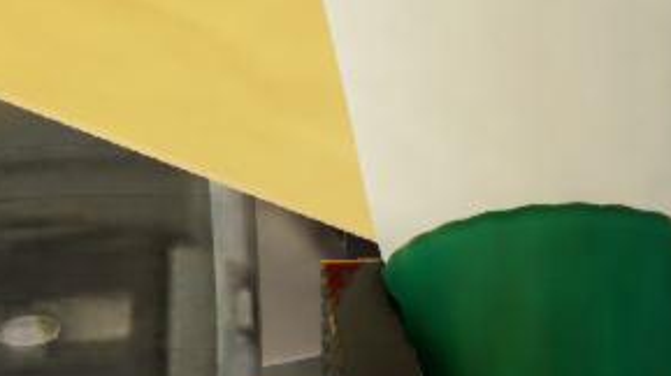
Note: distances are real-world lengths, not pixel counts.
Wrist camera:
| the spot at <70, 277> → the spot at <52, 56> length | 0.561 m |
| more distant: the spot at <105, 175> or the spot at <509, 110> | the spot at <105, 175> |
| the spot at <504, 233> camera range | 0.148 m |
| the spot at <272, 124> camera depth | 0.457 m |
| the spot at <272, 124>–the spot at <105, 175> distance | 0.537 m |
| Euclidean distance the spot at <244, 8> to the spot at <509, 110> | 0.252 m |
| viewer distance to the spot at <70, 277> | 0.960 m |
